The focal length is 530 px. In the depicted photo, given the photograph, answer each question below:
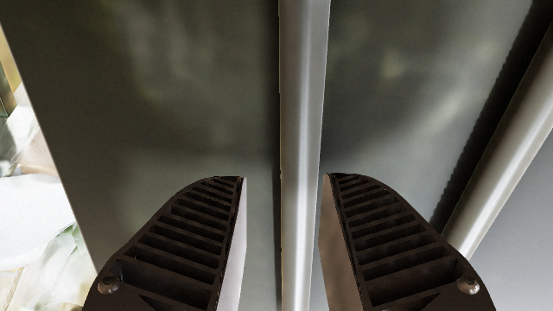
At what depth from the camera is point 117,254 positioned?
10.2 cm

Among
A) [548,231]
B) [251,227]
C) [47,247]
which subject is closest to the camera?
[548,231]

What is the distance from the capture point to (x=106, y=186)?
229 mm

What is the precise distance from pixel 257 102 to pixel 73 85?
0.066m

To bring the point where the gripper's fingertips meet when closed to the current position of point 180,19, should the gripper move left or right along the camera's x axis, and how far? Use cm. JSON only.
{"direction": "left", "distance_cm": 3.0}

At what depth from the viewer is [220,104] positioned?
0.594ft

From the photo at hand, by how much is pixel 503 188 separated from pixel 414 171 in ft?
0.103

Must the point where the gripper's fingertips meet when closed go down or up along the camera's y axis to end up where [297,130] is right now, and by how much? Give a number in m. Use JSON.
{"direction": "up", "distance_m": 0.021}

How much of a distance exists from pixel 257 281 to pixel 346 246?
17.0 centimetres

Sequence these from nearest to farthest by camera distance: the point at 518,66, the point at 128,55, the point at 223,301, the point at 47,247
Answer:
the point at 223,301, the point at 518,66, the point at 128,55, the point at 47,247

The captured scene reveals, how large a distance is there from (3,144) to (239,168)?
1.099 metres

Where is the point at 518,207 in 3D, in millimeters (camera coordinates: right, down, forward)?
(87, 19, 191)

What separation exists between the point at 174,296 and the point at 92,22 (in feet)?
0.330

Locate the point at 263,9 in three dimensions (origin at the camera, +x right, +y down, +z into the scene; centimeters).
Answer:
(-0.4, -4.1, 15.0)

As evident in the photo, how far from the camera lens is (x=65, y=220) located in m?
1.287

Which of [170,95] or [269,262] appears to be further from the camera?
[269,262]

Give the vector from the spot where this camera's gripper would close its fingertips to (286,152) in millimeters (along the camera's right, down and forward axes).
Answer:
(1, -14, 37)

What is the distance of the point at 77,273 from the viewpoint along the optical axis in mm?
1368

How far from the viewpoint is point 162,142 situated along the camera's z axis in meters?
0.201

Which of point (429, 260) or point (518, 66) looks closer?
point (429, 260)

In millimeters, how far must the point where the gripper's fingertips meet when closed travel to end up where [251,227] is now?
98

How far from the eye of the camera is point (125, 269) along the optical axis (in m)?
0.103

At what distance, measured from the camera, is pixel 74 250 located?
1428mm

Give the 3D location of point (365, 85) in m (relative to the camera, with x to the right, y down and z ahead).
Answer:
(0.027, -0.021, 0.164)

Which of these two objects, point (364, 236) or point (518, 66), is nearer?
point (364, 236)

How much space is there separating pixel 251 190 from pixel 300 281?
1.95 inches

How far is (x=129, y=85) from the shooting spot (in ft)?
0.598
